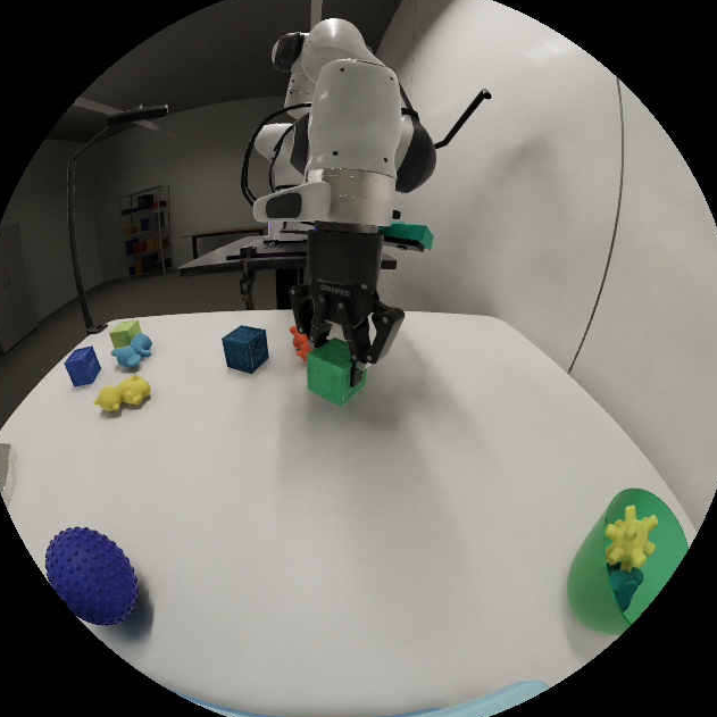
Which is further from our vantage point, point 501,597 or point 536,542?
point 536,542

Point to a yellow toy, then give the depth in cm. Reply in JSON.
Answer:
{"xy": [134, 392], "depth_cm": 28.5}

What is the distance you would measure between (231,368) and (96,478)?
10.89 inches

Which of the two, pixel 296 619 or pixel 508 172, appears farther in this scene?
pixel 508 172

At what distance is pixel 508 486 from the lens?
24.3 centimetres

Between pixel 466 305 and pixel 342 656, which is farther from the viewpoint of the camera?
pixel 466 305

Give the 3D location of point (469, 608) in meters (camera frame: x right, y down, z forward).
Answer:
(0.092, 0.207, 0.134)

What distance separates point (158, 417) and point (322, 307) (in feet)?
0.899

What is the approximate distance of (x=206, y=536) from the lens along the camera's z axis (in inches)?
6.80

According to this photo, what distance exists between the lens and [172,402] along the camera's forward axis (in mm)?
313

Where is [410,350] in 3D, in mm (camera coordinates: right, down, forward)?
(100, -15, 498)

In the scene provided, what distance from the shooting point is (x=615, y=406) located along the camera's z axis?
1.104 ft

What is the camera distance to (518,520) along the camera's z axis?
204mm

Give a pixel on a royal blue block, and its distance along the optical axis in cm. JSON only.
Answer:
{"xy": [82, 363], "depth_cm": 28.4}

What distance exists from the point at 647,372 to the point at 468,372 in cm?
36.6

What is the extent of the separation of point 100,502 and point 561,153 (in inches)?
40.76

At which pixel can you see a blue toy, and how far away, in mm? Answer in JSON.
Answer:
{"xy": [123, 355], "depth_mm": 344}

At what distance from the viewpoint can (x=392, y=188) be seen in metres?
0.199

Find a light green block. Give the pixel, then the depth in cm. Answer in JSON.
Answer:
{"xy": [127, 332], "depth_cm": 38.0}

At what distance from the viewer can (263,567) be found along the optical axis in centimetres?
16.1

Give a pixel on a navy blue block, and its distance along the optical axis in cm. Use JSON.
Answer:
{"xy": [244, 342], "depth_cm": 36.8}

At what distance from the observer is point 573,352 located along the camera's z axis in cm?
45.6
